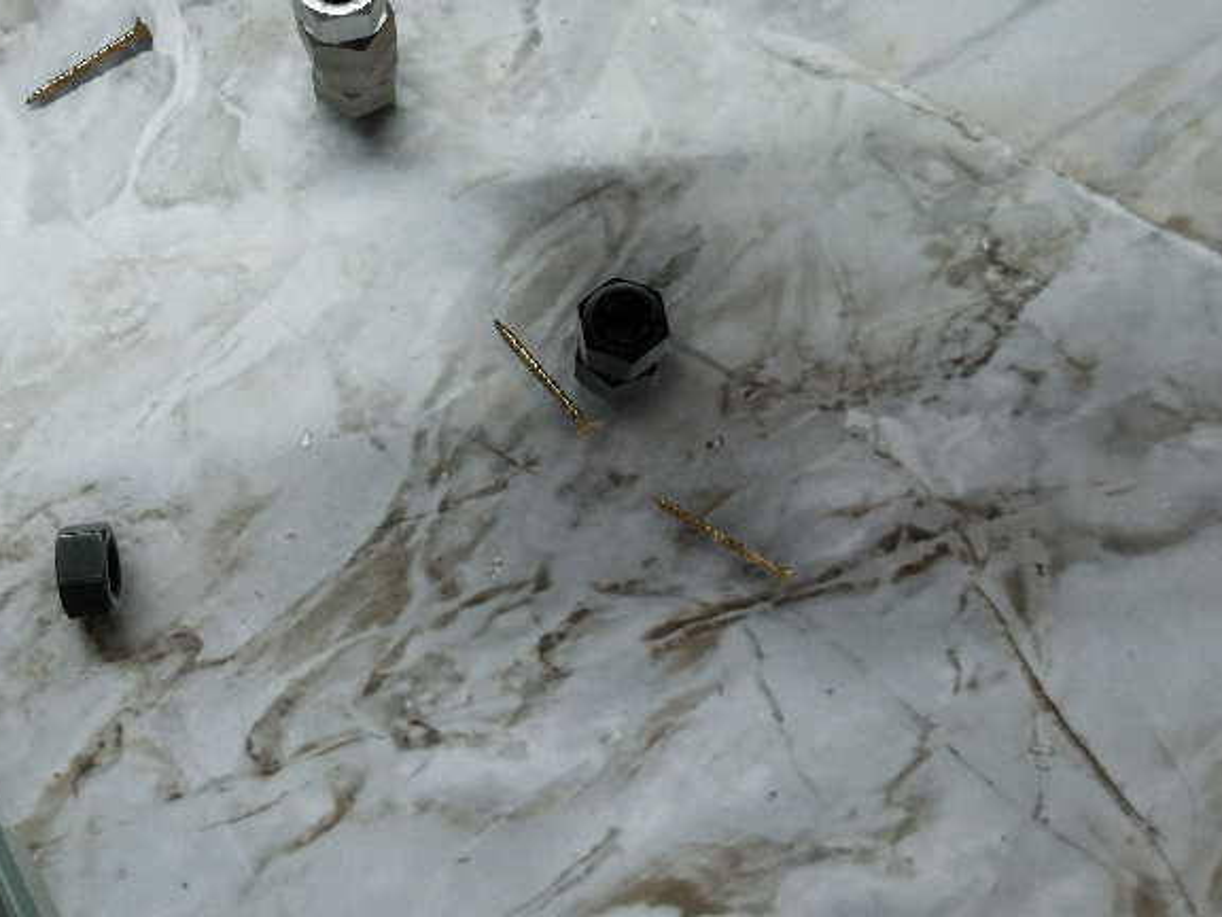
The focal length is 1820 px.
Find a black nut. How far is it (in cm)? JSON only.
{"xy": [643, 304], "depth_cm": 44.7}
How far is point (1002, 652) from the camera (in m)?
0.438
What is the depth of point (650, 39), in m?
0.502
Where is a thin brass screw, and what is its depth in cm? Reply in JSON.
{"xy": [771, 567], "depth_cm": 44.1}
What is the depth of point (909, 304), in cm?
47.2
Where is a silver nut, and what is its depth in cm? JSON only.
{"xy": [332, 79], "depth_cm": 47.8}
